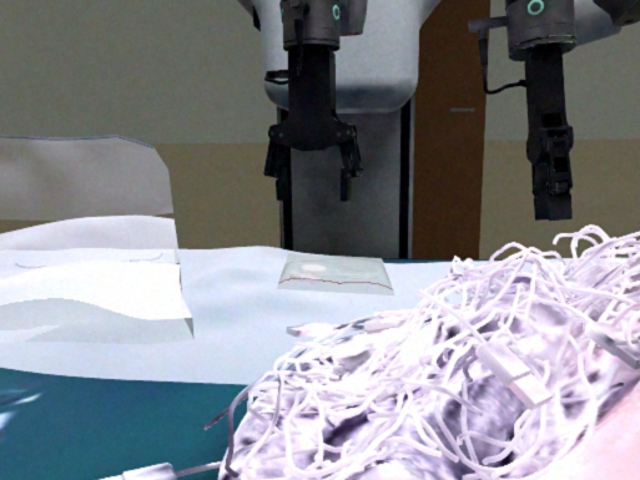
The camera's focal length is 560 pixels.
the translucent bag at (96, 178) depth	22.9 inches
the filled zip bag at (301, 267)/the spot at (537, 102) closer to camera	The spot at (537, 102)
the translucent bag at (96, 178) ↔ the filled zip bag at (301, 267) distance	9.0 inches
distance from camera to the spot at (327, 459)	9.6 inches
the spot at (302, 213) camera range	37.2 inches
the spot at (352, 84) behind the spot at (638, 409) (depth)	20.5 inches
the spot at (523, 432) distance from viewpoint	9.5 inches
